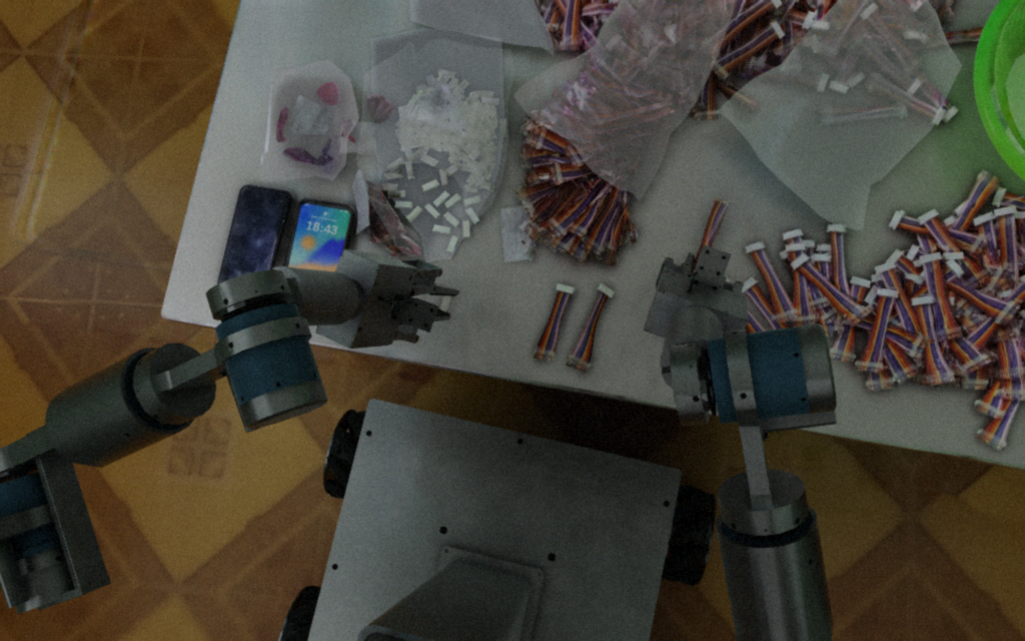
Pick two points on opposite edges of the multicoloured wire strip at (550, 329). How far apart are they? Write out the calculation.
Actual size ≈ 8.4 cm
Opposite edges: (543, 359), (560, 291)
Size in the image = √((560 - 543)² + (359 - 291)²) = 70 px
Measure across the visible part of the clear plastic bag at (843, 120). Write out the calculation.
Actual size ≈ 26.2 cm
Opposite edges: (779, 179), (943, 31)
Size in the image = √((943 - 779)² + (179 - 31)²) = 221 px
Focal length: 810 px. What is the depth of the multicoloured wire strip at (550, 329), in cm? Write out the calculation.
Depth = focal length × actual size / size in the image = 810 × 8.4 / 70 = 97.2 cm
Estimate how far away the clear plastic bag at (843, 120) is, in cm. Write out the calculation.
Depth = focal length × actual size / size in the image = 810 × 26.2 / 221 = 96.0 cm
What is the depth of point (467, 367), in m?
0.968
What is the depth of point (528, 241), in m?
0.986
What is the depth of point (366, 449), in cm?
141.1
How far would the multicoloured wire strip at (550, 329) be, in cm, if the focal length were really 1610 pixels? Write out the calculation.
Depth = focal length × actual size / size in the image = 1610 × 8.4 / 70 = 193.2 cm
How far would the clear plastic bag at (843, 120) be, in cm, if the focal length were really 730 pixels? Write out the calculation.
Depth = focal length × actual size / size in the image = 730 × 26.2 / 221 = 86.5 cm
